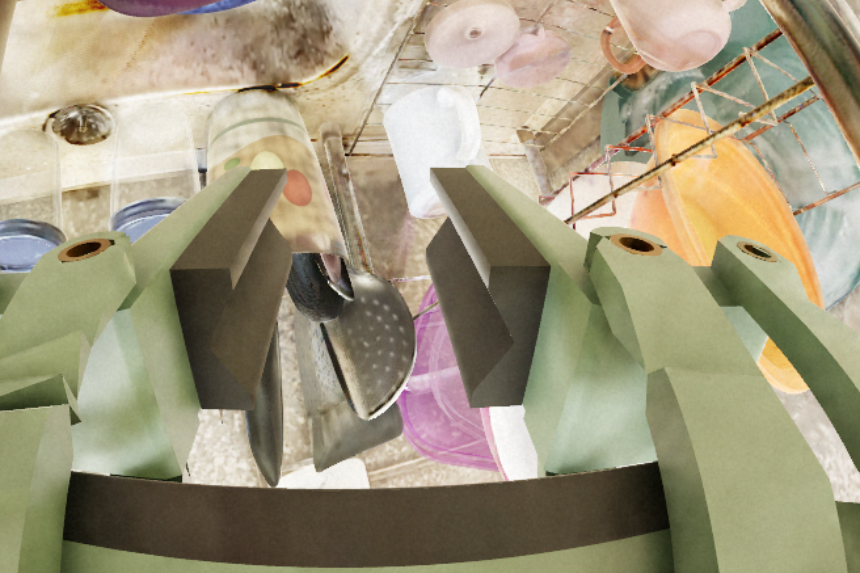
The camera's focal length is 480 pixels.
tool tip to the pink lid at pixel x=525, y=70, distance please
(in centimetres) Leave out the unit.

34.8

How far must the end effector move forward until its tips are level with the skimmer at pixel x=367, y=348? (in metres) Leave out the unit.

0.212

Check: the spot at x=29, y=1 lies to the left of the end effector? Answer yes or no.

Yes.

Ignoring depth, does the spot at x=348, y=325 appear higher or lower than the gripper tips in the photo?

Lower.

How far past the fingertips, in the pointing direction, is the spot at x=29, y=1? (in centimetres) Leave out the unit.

29.9

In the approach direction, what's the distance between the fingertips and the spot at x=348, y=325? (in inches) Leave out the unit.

9.0

